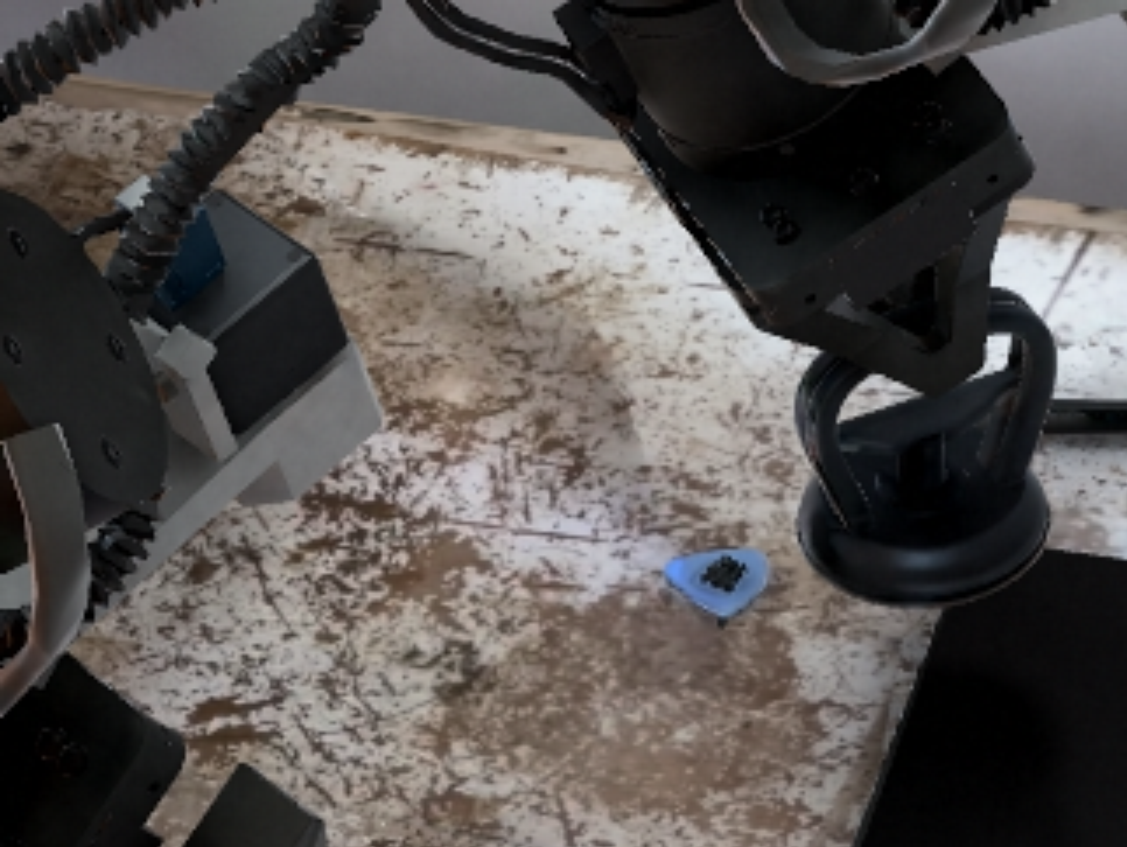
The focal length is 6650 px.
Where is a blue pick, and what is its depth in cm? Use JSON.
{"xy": [712, 603], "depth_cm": 155.6}
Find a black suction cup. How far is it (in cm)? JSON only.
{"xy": [869, 526], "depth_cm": 148.7}
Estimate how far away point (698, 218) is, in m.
1.382
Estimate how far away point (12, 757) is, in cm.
115.7
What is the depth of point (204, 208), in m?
1.181
